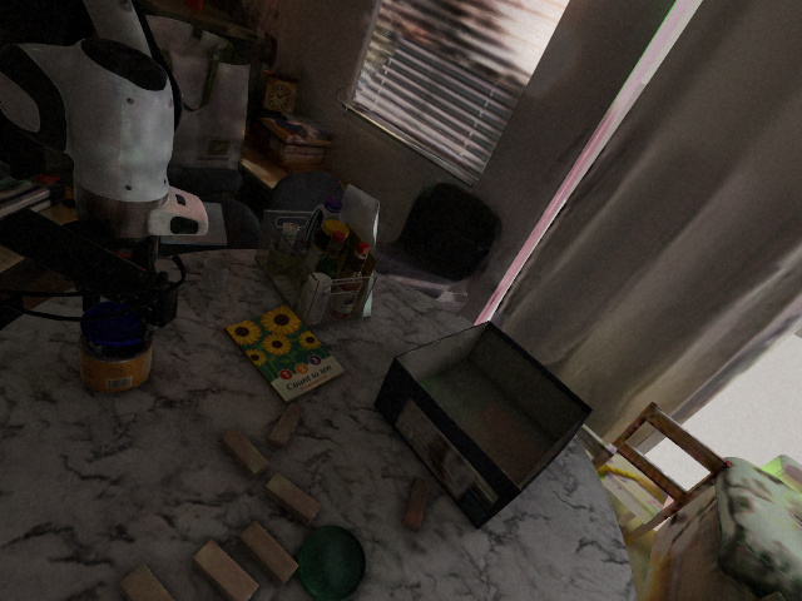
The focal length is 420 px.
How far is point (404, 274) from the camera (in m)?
1.755
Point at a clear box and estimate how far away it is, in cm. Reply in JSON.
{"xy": [275, 266], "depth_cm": 88.5}
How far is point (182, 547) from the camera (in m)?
0.474
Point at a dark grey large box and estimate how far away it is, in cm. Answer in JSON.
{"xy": [466, 438], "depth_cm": 61.3}
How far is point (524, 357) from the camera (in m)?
0.866
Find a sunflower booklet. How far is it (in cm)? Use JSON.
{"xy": [277, 334], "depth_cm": 77.7}
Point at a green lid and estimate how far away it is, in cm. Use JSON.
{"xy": [331, 580], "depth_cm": 50.0}
